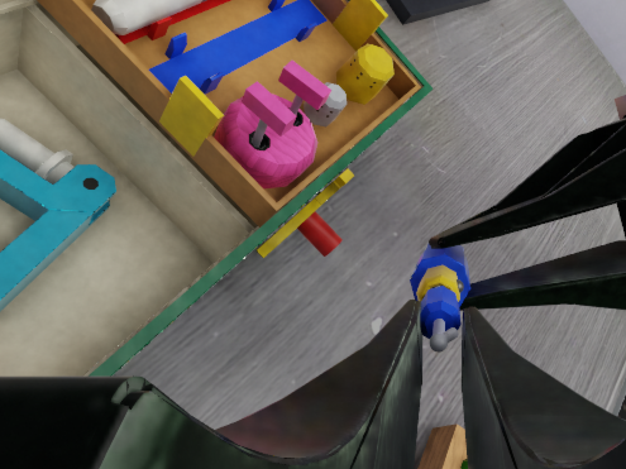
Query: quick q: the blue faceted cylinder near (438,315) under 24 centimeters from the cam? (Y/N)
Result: Y
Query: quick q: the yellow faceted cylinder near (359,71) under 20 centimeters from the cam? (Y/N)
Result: N
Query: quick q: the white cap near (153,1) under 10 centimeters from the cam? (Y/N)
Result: N
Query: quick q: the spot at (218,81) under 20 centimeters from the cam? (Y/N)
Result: N
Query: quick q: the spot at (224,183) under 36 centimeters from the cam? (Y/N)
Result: Y
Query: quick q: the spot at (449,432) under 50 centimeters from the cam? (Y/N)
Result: Y
